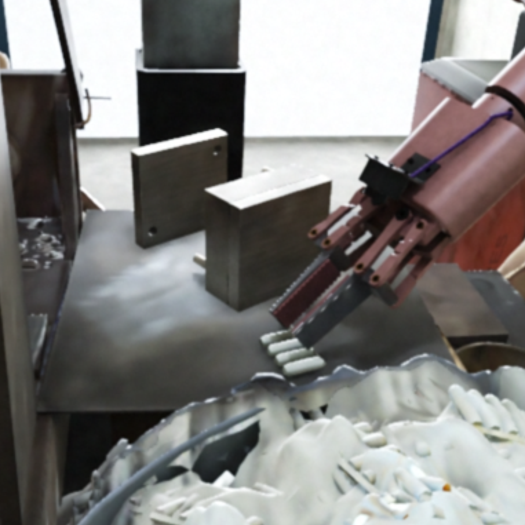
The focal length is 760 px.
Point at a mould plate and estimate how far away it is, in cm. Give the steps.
Pixel: (177, 179)
Edge pixels: (178, 139), (183, 236)
Size in the image = √((183 - 178)² + (236 - 139)²) = 97 px
Physical size ≈ 9.3 cm
Distance from the camera = focal length · physical size / size in the image = 760 · 9.3 / 97 = 72.9 cm
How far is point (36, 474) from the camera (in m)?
0.46
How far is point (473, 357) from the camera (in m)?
0.68
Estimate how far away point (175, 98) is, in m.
0.96
